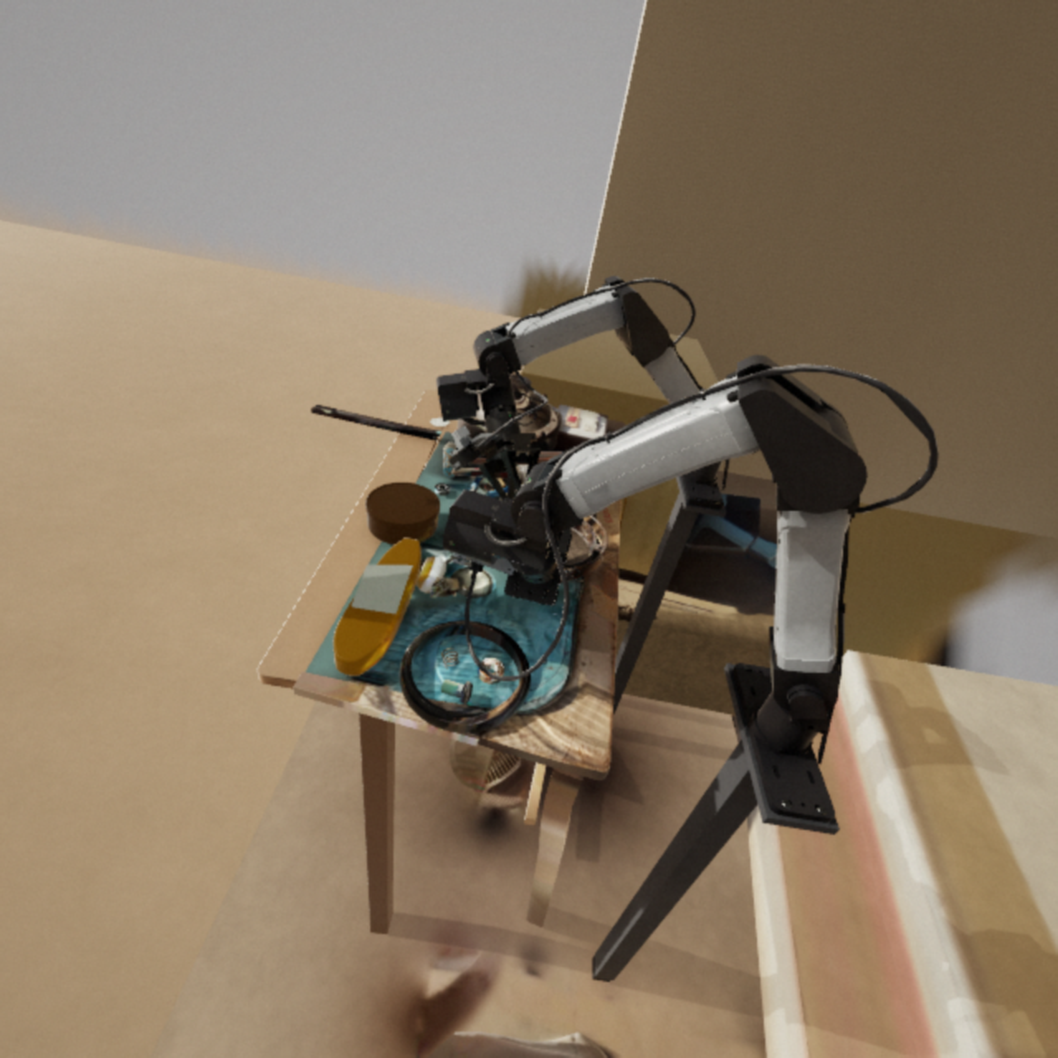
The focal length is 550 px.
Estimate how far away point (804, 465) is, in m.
0.437
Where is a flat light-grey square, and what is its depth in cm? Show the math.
Location: (379, 592)
Edge pixels: (362, 579), (403, 593)
Size in the image = sqrt((403 - 362)^2 + (593 - 579)^2) = 43 px
Real size ≈ 5.9 cm
Depth = focal length * real size / size in the image = 550 * 5.9 / 43 = 75.5 cm
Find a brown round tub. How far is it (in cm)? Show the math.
Location: (384, 509)
Edge pixels: (366, 514), (439, 514)
Size in the image = 439 - 366 = 73 px
Real size ≈ 10.9 cm
Depth = focal length * real size / size in the image = 550 * 10.9 / 73 = 82.1 cm
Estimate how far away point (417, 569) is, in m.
0.787
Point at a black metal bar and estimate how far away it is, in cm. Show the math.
Location: (318, 410)
Edge pixels: (310, 408), (439, 436)
Size in the image = sqrt((439 - 310)^2 + (436 - 408)^2) = 132 px
Real size ≈ 27.6 cm
Depth = focal length * real size / size in the image = 550 * 27.6 / 132 = 115.0 cm
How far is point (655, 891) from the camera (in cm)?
92.6
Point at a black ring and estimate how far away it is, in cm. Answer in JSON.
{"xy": [514, 705], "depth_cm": 64.8}
